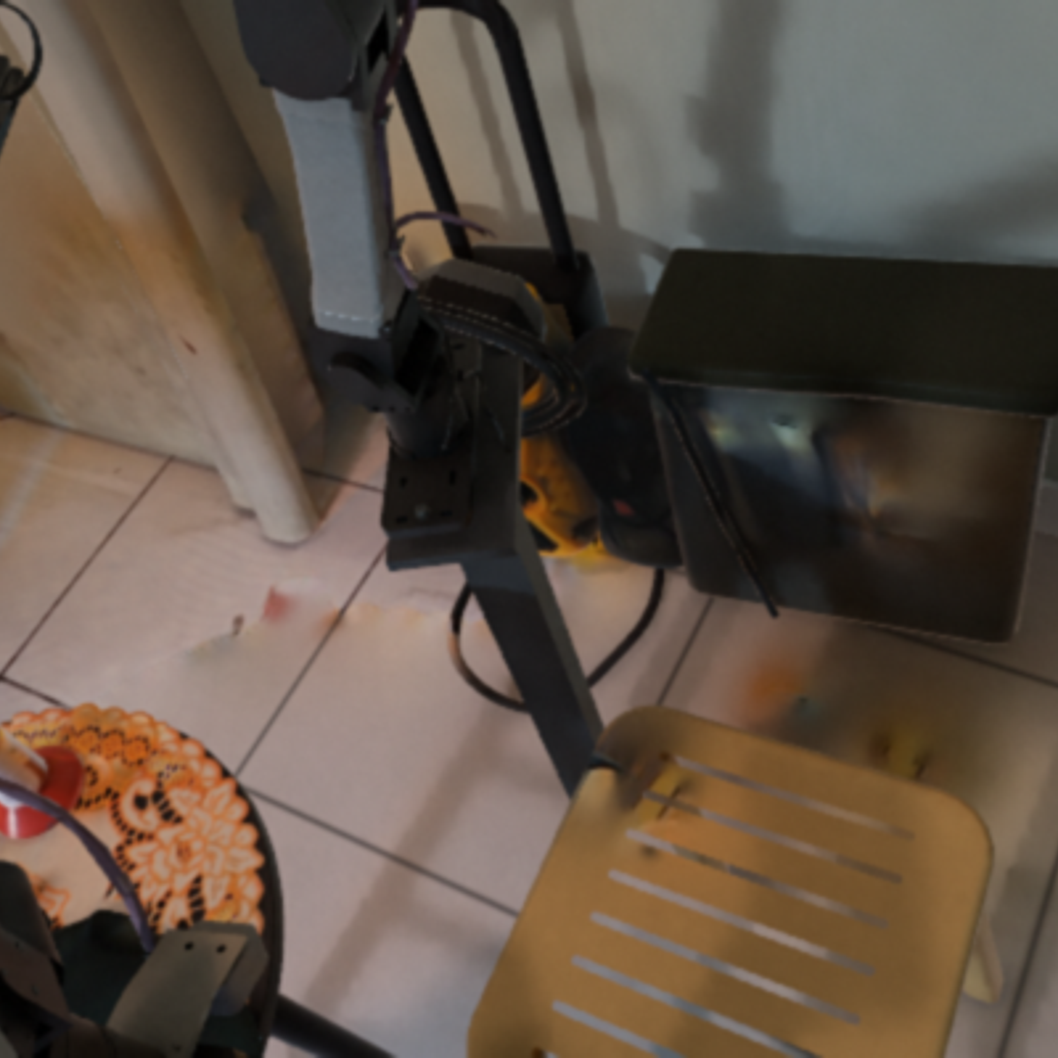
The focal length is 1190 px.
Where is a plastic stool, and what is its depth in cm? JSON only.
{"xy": [625, 760], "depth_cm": 104.9}
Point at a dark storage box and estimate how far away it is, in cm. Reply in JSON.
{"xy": [858, 406], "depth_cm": 123.2}
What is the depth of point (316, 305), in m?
0.822
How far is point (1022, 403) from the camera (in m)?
1.132
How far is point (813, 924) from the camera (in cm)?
92.6
